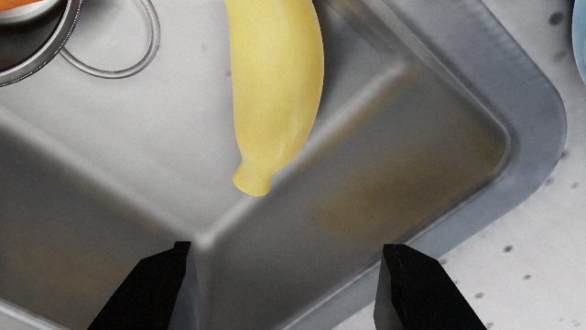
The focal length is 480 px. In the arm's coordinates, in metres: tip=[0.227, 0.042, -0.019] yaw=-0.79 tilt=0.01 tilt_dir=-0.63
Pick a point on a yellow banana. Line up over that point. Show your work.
Yellow banana: pixel (280, 30)
Going straight down, the gripper lands at: (288, 139)
Error right in the image ≈ -0.003 m
Error up in the image ≈ 0.041 m
Image right, in the arm's axes = (cos(yaw), sin(yaw)) = (cos(-0.79), sin(-0.79)) = (0.704, -0.710)
Image up, in the arm's axes = (-sin(yaw), cos(yaw)) = (0.710, 0.704)
Move = error right × image right + error up × image up = -0.003 × (0.704, -0.710) + 0.041 × (0.710, 0.704) = (0.027, 0.031) m
New position = tip + move = (0.227, 0.042) + (0.027, 0.031) = (0.254, 0.073) m
Distance to move = √(0.027² + 0.031²) = 0.041 m
Lined up before moving (within 0.02 m)? 0.041 ≥ 0.02, so no
